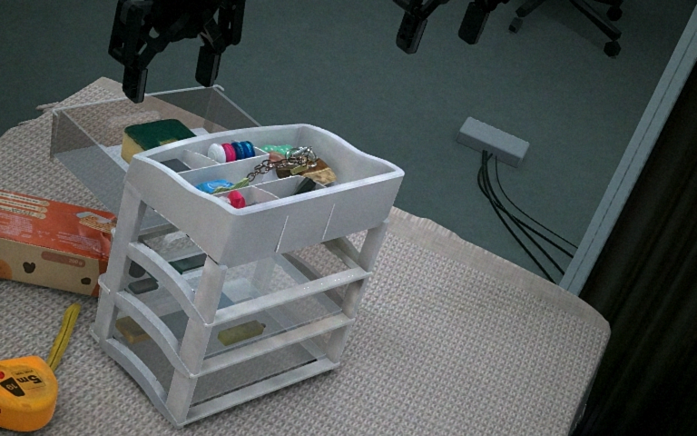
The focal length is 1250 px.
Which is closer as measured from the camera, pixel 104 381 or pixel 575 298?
pixel 104 381

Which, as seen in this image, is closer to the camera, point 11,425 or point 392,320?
point 11,425

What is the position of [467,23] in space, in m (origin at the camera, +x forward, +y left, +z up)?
(1.231, -0.118, 0.192)

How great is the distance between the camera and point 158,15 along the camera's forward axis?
115.6 centimetres

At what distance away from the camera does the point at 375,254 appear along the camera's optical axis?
121.4 centimetres

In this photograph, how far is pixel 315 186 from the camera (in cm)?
112.9

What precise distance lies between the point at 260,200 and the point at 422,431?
1.044 ft

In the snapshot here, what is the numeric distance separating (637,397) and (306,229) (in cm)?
80.6

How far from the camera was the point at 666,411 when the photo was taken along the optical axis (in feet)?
5.566

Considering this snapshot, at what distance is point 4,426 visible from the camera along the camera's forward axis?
108.4 centimetres

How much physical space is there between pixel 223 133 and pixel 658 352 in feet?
2.585

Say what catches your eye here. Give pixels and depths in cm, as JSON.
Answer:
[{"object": "yellow tape measure", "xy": [26, 401], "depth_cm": 108.0}, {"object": "dark metal links", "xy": [255, 168], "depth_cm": 115.8}, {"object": "white drawer organizer", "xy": [179, 327], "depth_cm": 113.2}]

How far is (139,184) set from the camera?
1112 millimetres

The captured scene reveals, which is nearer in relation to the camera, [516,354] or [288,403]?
[288,403]

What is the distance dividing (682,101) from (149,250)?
2.750 feet

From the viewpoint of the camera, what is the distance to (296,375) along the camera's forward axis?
1250 millimetres

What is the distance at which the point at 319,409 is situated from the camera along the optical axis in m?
1.238

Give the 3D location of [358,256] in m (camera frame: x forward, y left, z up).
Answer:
(1.231, -0.009, -0.038)
